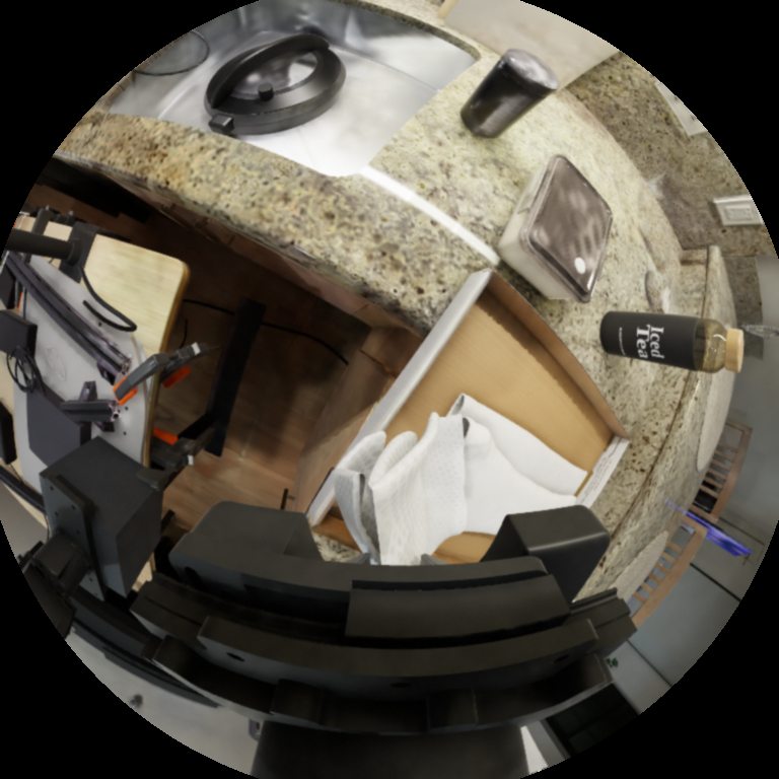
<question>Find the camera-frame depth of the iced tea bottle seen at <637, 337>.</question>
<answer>around 0.27 meters</answer>
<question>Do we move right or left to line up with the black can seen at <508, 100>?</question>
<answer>right</answer>
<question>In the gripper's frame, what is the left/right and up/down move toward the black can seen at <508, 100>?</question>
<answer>0.12 meters right and 0.38 meters up</answer>
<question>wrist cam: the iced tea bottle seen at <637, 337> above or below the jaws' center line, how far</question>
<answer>0.12 meters up</answer>
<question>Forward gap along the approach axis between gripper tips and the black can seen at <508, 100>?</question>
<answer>around 0.14 meters</answer>
